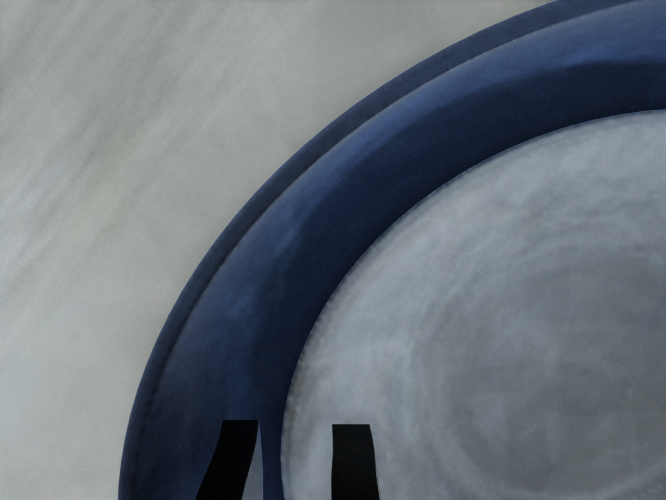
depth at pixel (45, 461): 17.1 cm
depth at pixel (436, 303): 14.8 cm
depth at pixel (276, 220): 10.9 cm
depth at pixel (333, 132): 8.0 cm
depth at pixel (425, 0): 14.5 cm
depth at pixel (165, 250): 15.8 cm
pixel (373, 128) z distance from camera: 10.6 cm
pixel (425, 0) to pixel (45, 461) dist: 14.7 cm
